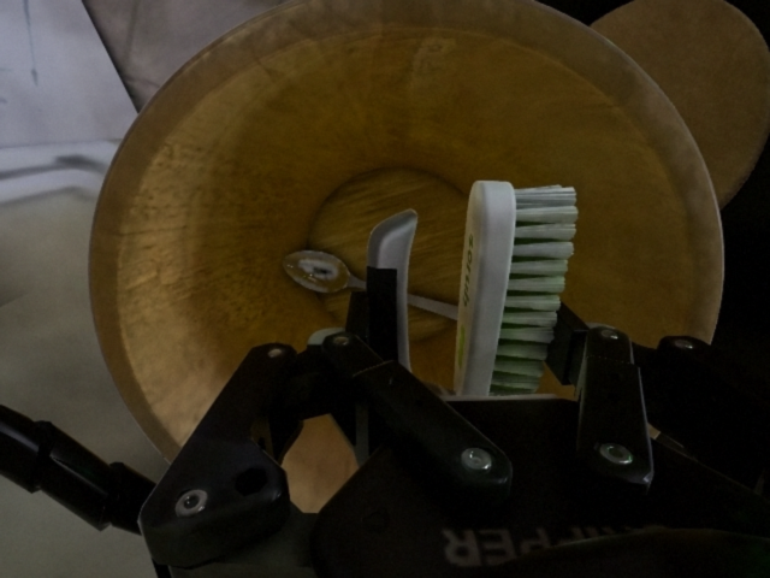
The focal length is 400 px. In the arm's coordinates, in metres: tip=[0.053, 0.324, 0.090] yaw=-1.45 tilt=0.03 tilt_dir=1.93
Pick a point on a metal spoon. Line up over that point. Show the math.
Metal spoon: pixel (307, 266)
Where the gripper would land: (416, 219)
Offset right in the picture ~ -0.088 m
Offset up in the picture ~ -0.036 m
Picture right, in the arm's axes = (cos(yaw), sin(yaw)) = (cos(-1.45), sin(-1.45)) = (0.121, -0.993)
Picture up, in the arm's axes = (-sin(yaw), cos(yaw)) = (0.993, 0.121)
Move = offset right * picture right + offset up * picture up = -0.088 * (0.121, -0.993) + (-0.036) * (0.993, 0.121) = (-0.046, 0.083) m
Target = tip + move = (0.053, 0.324) + (-0.046, 0.083) = (0.007, 0.407) m
Distance to move = sqrt((-0.046)**2 + 0.083**2) = 0.095 m
Lined up already (within 0.02 m)? 0.095 >= 0.02, so no
